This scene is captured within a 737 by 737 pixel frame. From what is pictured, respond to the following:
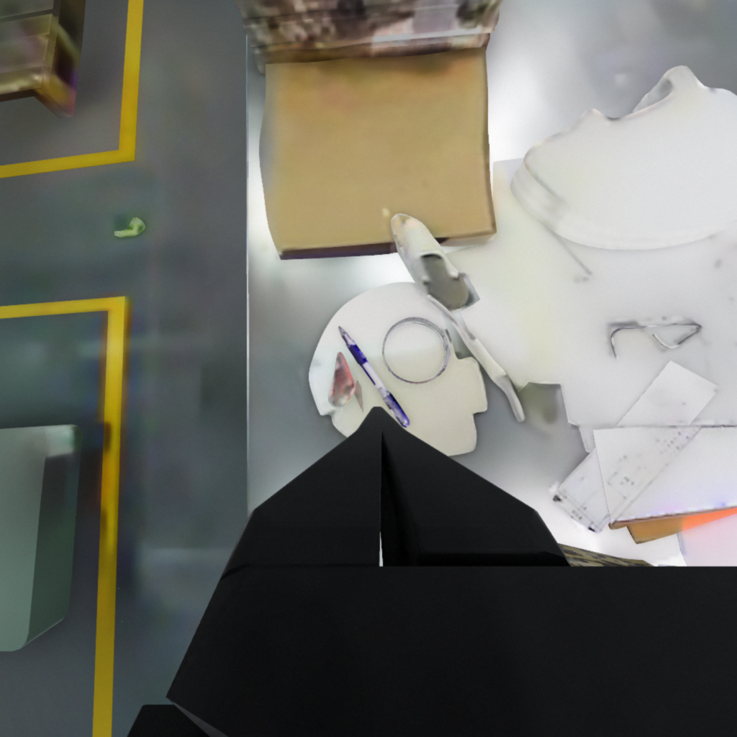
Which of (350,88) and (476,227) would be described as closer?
(476,227)

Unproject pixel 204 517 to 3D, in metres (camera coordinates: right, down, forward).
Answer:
(-0.694, 0.633, 1.043)

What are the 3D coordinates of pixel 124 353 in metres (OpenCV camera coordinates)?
(-1.156, -0.070, 1.164)

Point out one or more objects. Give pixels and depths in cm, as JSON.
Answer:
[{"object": "wavy off-white strip", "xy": [465, 334], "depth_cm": 30.9}, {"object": "brown cardboard sheet", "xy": [425, 155], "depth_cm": 33.6}, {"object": "metallic grey ring", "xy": [398, 324], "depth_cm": 30.1}, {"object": "white paper", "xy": [683, 394], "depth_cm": 28.8}, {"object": "blue pen", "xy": [363, 364], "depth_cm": 30.4}, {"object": "white rounded slab", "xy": [688, 179], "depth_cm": 28.4}]

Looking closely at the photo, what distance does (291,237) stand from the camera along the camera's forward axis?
0.338 metres

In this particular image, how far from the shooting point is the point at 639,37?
13.81 inches

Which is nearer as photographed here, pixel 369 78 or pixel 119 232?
pixel 369 78

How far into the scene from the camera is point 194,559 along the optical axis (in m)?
1.026

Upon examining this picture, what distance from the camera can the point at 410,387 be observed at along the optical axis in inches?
12.13

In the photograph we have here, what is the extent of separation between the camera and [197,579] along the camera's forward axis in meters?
1.015

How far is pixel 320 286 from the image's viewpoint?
34.5 cm

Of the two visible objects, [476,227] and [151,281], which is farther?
[151,281]

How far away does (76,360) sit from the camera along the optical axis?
46.44 inches

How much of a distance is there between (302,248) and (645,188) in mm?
419

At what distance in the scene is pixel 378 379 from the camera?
0.991 feet

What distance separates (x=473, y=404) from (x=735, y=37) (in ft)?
2.062

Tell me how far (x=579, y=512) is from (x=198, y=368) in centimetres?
133.4

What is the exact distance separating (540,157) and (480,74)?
159 mm
